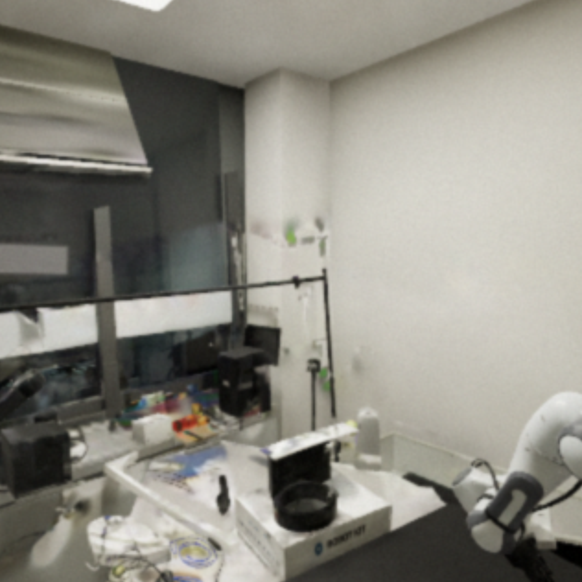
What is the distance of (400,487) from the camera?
185.2 centimetres

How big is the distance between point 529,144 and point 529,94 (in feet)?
0.730

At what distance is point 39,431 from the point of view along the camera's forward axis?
1733mm

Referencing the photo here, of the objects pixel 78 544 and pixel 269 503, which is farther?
pixel 78 544

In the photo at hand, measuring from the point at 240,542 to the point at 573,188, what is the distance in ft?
6.441

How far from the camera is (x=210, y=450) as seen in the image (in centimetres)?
217.6

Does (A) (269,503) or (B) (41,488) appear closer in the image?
(A) (269,503)

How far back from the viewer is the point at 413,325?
2706 millimetres

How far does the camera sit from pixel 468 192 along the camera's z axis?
240.5cm

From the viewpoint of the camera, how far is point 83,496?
1.908 metres

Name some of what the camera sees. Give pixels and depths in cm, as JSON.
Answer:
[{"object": "white cardboard box", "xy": [369, 520], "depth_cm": 149.4}, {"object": "black coiled strap", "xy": [306, 507], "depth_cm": 148.9}]

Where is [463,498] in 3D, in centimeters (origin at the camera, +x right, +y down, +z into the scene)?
(40.3, 49.8, 113.6)

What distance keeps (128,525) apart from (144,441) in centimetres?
62.3

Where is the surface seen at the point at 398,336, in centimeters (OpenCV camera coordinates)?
(61.7, 27.0, 278.5)

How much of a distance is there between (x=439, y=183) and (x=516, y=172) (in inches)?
15.35

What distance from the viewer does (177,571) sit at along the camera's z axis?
4.460 feet

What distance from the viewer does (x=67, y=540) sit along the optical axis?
1870 millimetres
